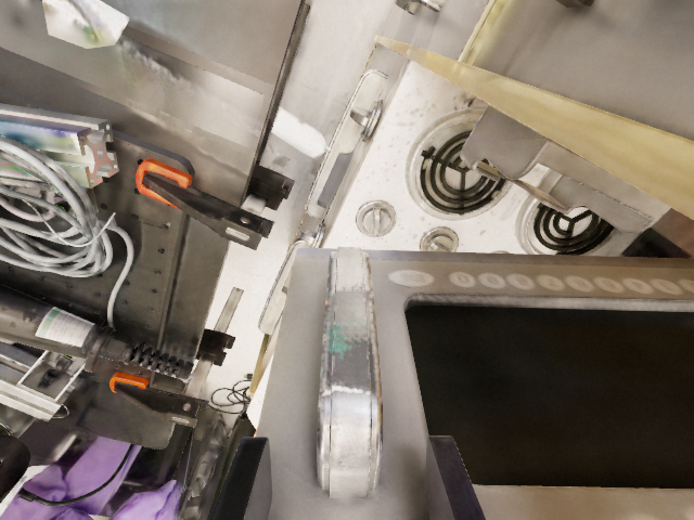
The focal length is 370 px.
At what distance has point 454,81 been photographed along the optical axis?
0.717ft

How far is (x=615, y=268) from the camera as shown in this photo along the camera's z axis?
0.22 metres

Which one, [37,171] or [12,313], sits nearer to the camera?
[37,171]

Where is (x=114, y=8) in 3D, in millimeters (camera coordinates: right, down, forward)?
(-153, -165, 240)

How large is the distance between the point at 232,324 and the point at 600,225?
1.17 m

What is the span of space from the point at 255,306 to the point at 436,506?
124.9 cm

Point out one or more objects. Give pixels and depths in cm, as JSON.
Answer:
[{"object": "stove knob", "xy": [376, 222], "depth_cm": 45.9}, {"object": "coiled grey cable", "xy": [58, 180], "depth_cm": 22.7}]

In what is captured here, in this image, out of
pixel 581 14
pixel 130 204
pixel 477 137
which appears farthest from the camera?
pixel 130 204

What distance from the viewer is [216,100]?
0.884 ft

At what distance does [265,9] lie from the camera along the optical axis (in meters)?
0.24

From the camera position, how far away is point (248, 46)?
251mm

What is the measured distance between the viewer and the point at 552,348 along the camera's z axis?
176 mm

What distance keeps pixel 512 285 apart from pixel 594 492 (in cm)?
10.7

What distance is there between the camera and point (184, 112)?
27.4 centimetres

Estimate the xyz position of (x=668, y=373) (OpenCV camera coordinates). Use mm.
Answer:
(145, 51, 165)

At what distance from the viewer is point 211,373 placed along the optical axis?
1.48 meters

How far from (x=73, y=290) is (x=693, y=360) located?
46.3 cm

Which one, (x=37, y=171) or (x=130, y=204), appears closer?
(x=37, y=171)
